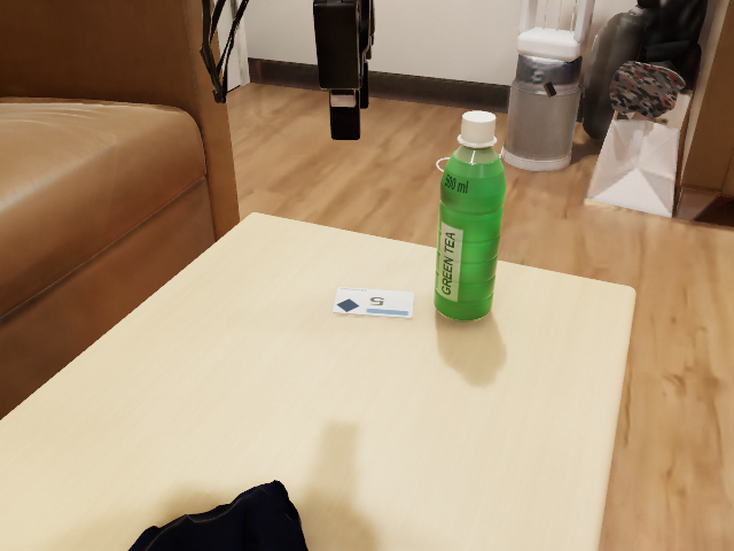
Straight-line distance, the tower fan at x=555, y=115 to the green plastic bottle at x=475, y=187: 1.514 metres.
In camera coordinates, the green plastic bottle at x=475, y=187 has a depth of 0.620 metres.
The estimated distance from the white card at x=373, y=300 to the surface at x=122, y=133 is 0.638 metres.
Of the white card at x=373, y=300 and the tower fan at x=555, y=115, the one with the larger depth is the tower fan.
